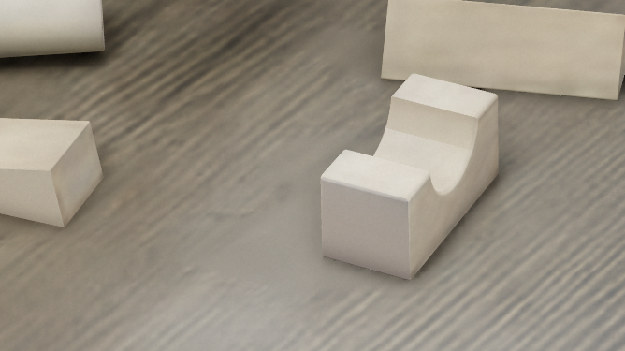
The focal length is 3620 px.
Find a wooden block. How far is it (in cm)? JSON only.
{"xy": [385, 202], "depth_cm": 103.8}
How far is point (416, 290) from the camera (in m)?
1.047
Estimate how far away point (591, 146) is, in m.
1.103
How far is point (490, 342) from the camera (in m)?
1.025
